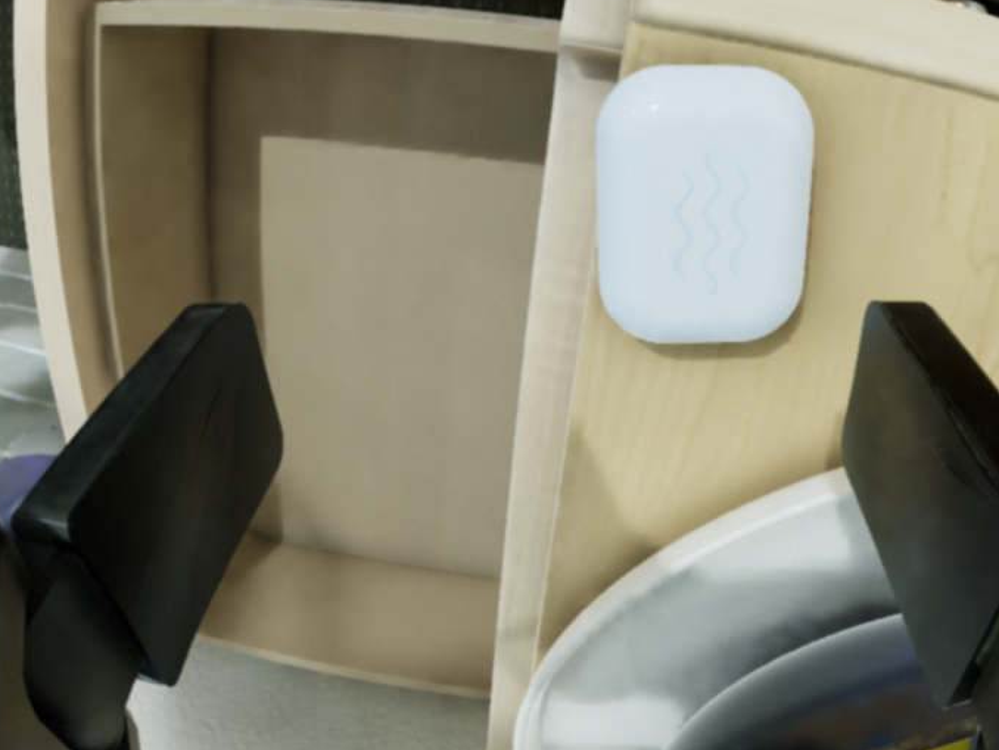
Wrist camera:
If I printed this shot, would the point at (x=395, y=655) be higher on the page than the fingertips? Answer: nope
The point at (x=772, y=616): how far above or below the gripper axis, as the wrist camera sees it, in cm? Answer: 13.7 centimetres down
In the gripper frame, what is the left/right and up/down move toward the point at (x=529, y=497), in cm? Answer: 1.8 centimetres to the left, 12.2 centimetres down
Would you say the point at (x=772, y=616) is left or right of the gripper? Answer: right
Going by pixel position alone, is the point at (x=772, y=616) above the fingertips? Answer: nope
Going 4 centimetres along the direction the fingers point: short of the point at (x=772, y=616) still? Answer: yep
